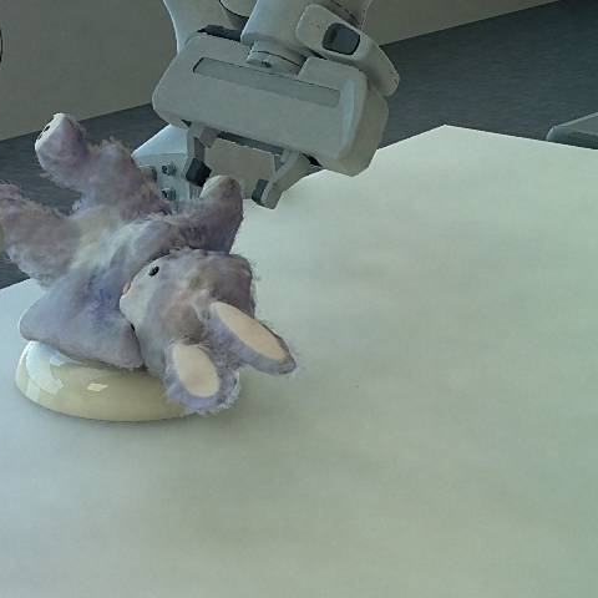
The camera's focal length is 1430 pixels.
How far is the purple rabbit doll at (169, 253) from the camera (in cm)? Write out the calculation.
True size ≈ 16.8 cm
Opposite edges: (41, 297), (241, 229)
Apparent size = √((241 - 41)² + (297 - 229)²) = 211 px
Depth = focal length · true size / apparent size = 1430 · 16.8 / 211 = 113.9 cm
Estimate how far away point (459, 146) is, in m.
1.92
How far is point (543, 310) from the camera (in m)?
1.32
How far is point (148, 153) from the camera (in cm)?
170.8
